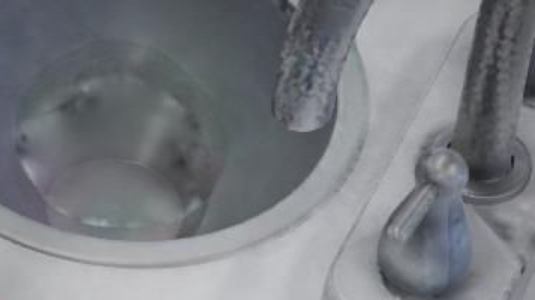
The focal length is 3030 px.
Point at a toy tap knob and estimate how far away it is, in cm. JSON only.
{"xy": [430, 215], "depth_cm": 92.9}
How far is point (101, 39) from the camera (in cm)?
109.4
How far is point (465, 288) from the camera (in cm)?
95.2
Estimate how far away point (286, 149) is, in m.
1.063
